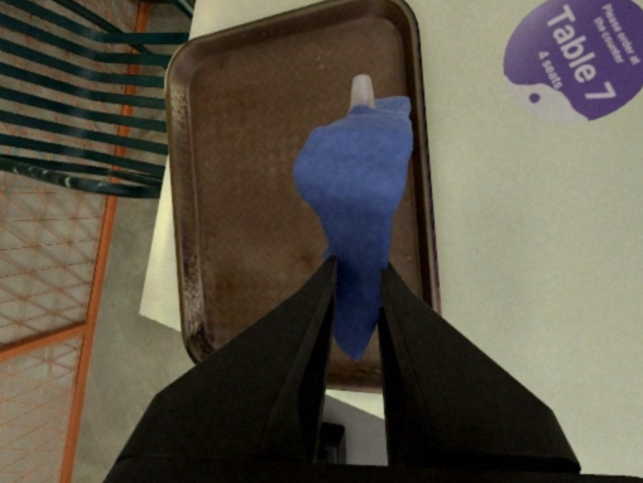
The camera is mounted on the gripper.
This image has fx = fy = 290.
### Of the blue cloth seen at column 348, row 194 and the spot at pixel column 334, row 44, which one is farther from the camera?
the spot at pixel column 334, row 44

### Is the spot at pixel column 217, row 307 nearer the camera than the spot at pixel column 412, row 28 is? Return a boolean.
false

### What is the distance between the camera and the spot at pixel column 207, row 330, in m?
roughly 0.411 meters

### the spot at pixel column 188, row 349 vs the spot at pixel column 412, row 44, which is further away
the spot at pixel column 188, row 349

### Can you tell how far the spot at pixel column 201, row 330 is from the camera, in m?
roughly 0.409 meters

